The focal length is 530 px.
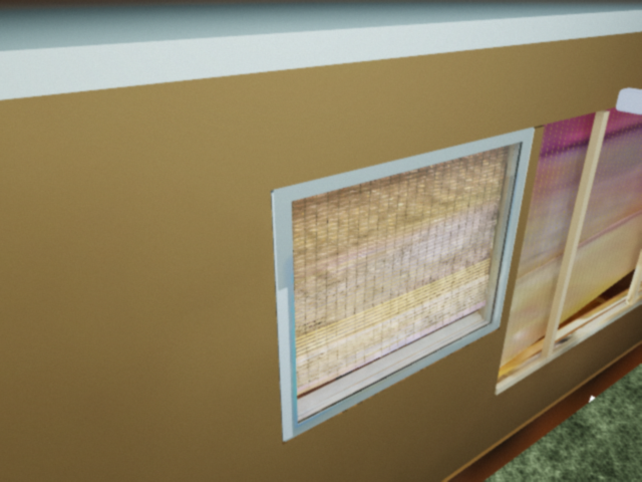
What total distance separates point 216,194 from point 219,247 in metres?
0.175

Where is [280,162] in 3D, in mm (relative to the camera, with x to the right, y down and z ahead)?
(-127, -246, 1660)

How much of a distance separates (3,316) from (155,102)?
666mm

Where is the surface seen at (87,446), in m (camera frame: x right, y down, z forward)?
(-0.715, 0.629, 1.627)

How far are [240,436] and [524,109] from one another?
178.6cm

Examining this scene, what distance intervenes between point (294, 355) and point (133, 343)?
0.639 metres

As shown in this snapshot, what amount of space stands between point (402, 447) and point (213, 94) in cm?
207.8

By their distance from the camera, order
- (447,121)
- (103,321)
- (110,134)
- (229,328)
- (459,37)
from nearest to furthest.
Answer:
(110,134) < (103,321) < (229,328) < (459,37) < (447,121)

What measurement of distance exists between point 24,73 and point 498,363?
2.702 m

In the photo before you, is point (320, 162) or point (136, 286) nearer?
point (136, 286)

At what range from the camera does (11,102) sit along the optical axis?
118.4 centimetres

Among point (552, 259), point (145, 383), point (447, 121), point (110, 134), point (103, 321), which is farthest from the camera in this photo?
point (552, 259)

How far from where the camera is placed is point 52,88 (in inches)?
48.07

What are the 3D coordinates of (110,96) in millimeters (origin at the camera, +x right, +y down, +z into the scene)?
(-515, -353, 1301)

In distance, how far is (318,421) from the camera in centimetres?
224.8

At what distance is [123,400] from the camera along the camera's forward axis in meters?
1.642

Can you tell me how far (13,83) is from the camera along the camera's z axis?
1.173 meters

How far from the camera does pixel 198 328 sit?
1.708 meters

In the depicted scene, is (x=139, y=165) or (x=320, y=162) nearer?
(x=139, y=165)

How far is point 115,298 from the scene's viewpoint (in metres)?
1.503

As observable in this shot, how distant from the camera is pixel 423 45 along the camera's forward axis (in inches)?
72.03

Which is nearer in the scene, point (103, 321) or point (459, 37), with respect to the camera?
point (103, 321)

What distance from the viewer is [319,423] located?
7.405 feet
